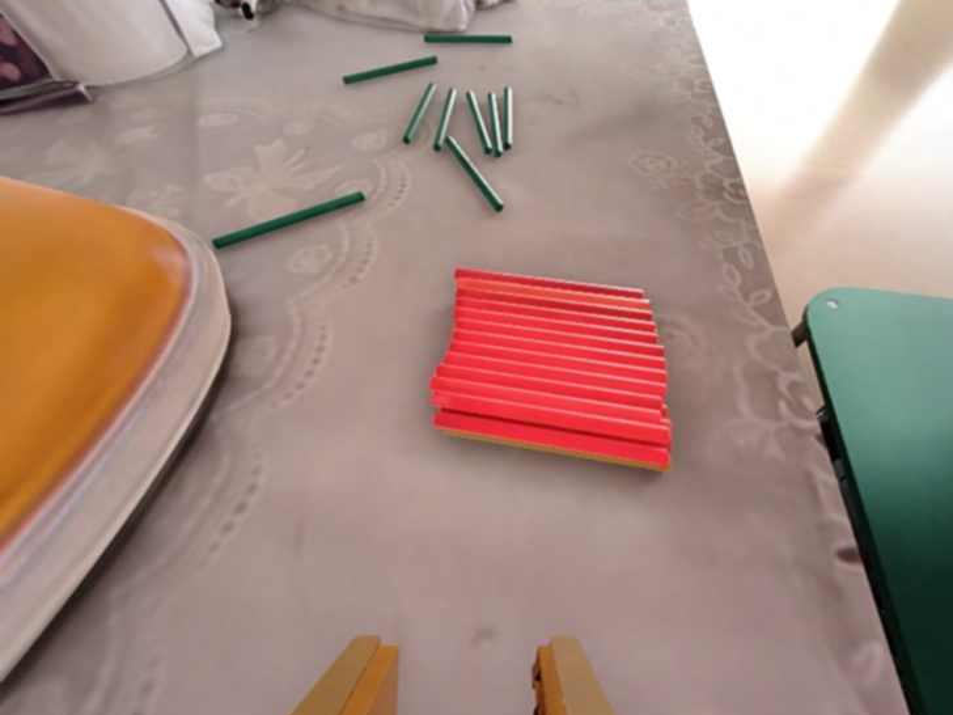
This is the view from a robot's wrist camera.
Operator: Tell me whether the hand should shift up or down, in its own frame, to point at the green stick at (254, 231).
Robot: up
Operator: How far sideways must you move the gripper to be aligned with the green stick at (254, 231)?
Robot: 11.5 centimeters to the left
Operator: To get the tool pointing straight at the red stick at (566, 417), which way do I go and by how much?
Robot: 2.6 centimeters to the right / 4.1 centimeters up
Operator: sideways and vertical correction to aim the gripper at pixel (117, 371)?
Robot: 10.4 centimeters to the left / 5.4 centimeters up
